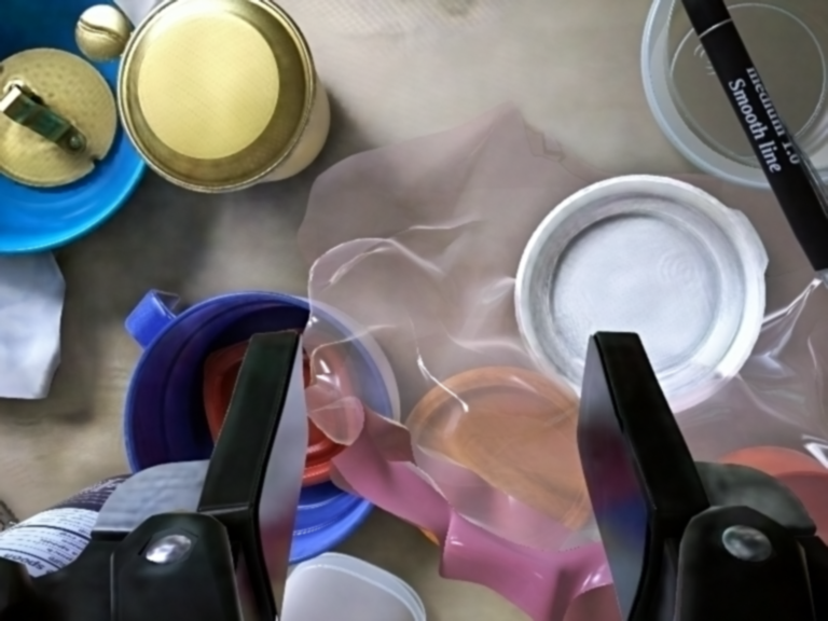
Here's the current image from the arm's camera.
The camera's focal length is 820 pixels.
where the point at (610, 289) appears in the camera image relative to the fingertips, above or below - above
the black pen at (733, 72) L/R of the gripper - right
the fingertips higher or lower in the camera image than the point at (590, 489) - higher
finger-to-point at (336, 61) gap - 25 centimeters
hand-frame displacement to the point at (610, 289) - right by 8 centimeters, down by 9 centimeters and forward by 19 centimeters
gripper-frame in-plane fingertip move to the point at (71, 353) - left by 16 centimeters and down by 14 centimeters
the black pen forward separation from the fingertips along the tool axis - 15 centimeters
